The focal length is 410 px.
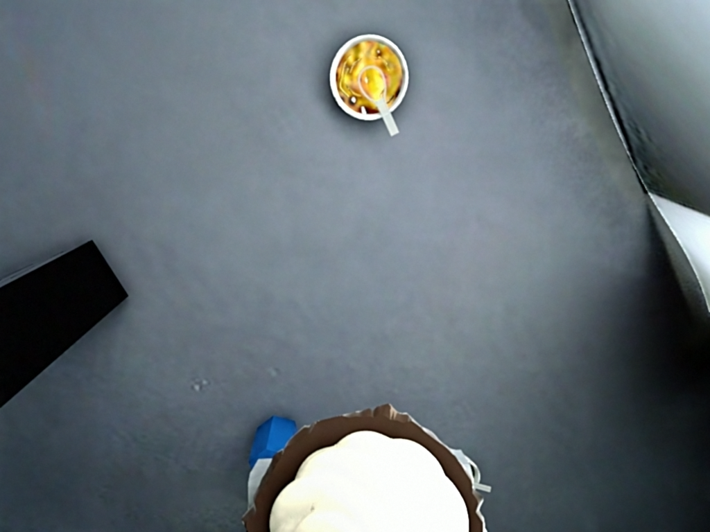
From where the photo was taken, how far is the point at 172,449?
31.3 centimetres

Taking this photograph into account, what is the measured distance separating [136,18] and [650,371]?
398mm

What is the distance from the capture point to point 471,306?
280 mm

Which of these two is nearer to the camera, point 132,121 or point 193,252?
point 132,121

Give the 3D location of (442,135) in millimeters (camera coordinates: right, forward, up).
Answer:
(51, 241, 76)

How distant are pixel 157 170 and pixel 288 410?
0.186 metres

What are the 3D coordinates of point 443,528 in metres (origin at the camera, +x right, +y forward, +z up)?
(0.020, 0.092, -0.058)

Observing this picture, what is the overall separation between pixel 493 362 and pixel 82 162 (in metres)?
0.292

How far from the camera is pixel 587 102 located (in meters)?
0.237

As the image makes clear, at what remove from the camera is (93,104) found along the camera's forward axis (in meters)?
0.228

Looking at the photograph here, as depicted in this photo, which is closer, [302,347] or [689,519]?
[302,347]

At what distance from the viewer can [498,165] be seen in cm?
24.8

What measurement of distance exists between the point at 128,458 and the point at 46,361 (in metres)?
0.161

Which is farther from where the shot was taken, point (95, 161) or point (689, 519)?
point (689, 519)

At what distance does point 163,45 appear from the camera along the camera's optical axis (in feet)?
0.720

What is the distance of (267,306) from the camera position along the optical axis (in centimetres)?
27.4

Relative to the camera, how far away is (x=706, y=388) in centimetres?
31.1

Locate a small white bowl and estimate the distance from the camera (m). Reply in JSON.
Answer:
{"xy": [367, 65], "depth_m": 0.212}
